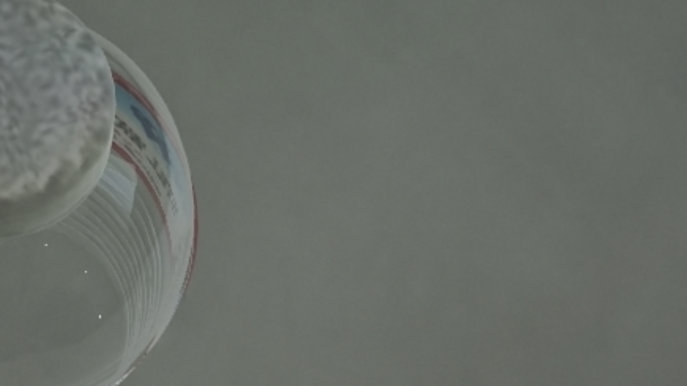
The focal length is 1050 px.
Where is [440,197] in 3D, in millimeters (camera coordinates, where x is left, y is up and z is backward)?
(-30, -2, -341)

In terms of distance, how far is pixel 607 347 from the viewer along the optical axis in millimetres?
344

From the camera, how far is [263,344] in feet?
1.02

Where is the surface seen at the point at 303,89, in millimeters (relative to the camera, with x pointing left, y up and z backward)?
(13, 33, -338)

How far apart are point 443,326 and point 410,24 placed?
10.0cm

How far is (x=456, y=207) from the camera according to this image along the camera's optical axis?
34.2cm

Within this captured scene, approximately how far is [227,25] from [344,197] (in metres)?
0.07

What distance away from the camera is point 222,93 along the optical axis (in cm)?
33.0

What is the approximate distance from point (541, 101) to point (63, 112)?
26.6 cm

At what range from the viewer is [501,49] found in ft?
1.19

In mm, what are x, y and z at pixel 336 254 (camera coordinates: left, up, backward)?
(3, -19, -326)

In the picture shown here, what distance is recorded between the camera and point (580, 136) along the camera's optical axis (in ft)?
1.19

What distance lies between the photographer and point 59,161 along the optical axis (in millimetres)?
112

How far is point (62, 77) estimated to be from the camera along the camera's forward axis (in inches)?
4.50

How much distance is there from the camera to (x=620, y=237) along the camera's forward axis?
355 mm
